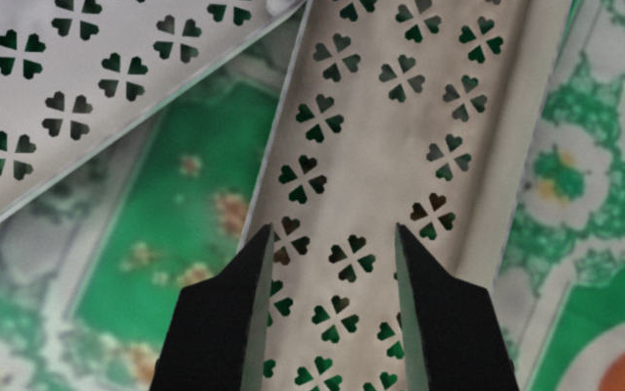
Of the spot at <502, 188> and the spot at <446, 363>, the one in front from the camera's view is the spot at <446, 363>.
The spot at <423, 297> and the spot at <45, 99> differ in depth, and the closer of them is the spot at <423, 297>.
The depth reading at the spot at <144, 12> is 12 in.
